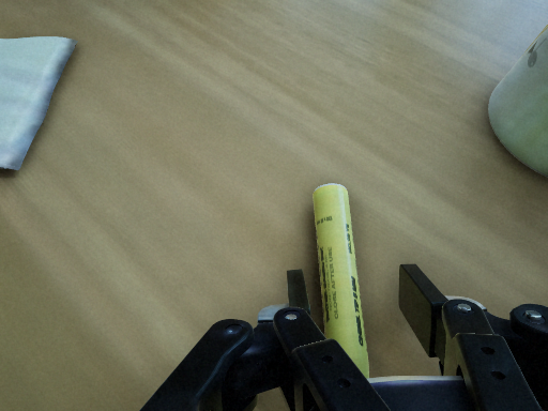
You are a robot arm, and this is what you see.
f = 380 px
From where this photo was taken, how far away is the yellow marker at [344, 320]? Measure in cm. It's about 16.0 centimeters away.
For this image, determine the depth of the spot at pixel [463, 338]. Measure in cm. 10.1 centimeters or so.
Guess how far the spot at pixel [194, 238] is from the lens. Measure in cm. Roughly 20.1 centimeters.
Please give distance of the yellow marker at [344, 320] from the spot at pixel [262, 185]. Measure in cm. About 9.0 centimeters apart.
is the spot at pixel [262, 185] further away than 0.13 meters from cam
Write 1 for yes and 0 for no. 1
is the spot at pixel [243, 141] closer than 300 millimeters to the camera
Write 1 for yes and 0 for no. 1
